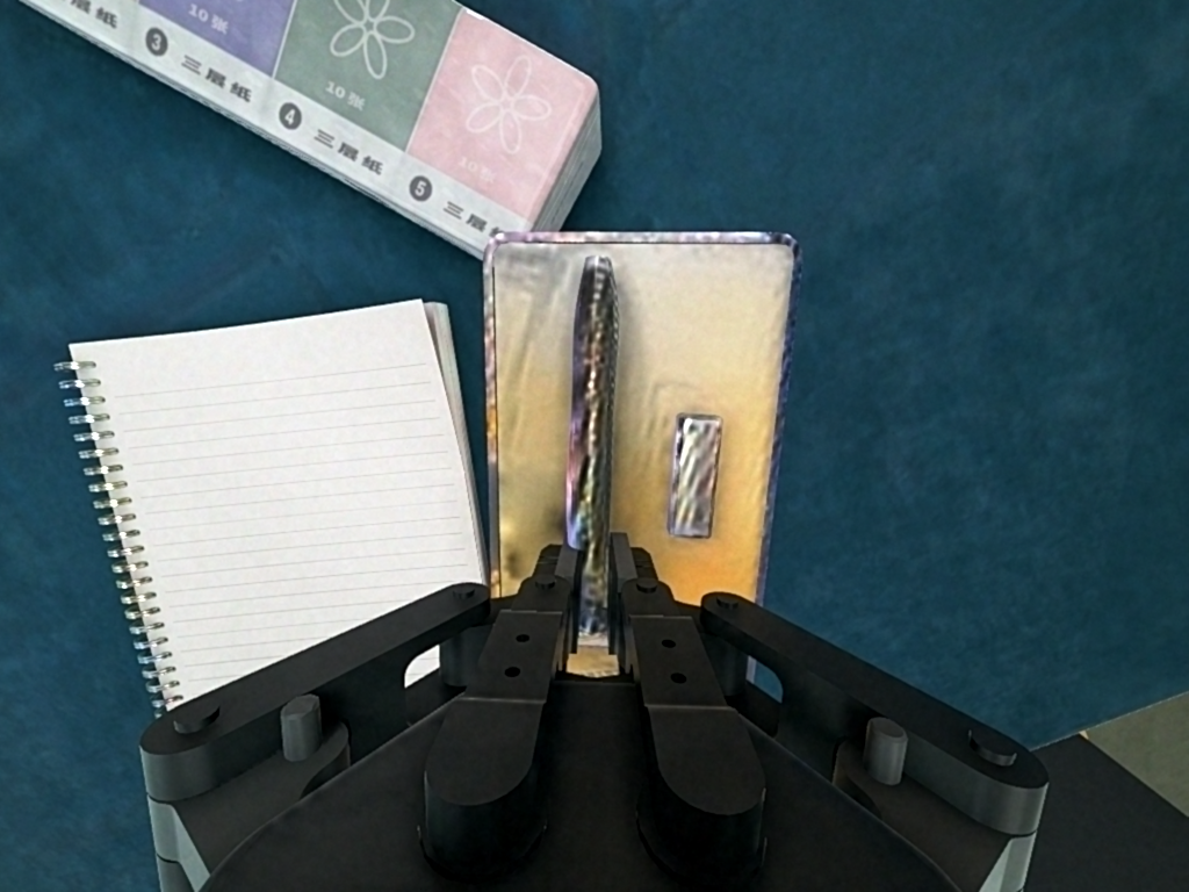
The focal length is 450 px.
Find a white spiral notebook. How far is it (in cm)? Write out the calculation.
Location: (264, 527)
Endpoints: (102, 534), (466, 429)
Size in pixels = sqrt((466 - 102)^2 + (534 - 429)^2) = 379 px
Actual size ≈ 19.7 cm
Depth = focal length * actual size / size in pixels = 450 * 19.7 / 379 = 23.4 cm
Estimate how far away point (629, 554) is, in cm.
13.2
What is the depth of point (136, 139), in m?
0.21
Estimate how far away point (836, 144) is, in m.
0.20
